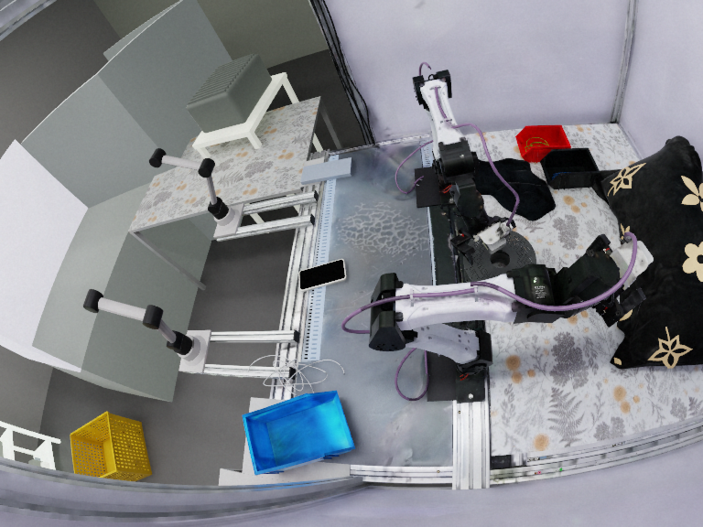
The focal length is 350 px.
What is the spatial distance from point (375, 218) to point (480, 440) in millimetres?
753

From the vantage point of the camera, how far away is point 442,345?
62.6cm

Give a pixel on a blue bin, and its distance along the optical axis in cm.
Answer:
(302, 435), 84.9 cm

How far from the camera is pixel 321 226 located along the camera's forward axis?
3.959 feet

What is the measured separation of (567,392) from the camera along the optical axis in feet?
2.303

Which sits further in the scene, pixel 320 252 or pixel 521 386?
pixel 320 252

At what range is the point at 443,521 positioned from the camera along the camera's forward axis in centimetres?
34.4

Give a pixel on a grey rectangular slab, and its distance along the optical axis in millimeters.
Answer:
(324, 174), 1319 millimeters

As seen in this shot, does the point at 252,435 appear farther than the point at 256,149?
No

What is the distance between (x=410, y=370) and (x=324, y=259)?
1.508ft

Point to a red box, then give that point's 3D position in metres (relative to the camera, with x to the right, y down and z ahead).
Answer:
[554,135], at (0.736, -0.464, 1.063)

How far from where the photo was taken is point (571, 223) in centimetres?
91.9

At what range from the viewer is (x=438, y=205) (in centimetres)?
110.1

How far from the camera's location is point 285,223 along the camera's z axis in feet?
4.027

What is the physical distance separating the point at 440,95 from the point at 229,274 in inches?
76.51

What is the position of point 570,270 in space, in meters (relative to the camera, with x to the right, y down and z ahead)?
(0.315, 0.010, 0.434)

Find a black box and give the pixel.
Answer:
(586, 169)

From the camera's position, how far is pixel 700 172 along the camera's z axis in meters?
0.584

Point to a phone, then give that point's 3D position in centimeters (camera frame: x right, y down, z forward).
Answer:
(326,274), at (-7.8, 3.6, 108.4)

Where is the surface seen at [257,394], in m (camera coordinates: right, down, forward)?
(-0.514, 0.720, 1.776)

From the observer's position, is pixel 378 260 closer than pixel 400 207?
Yes

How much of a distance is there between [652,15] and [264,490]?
60.13 inches
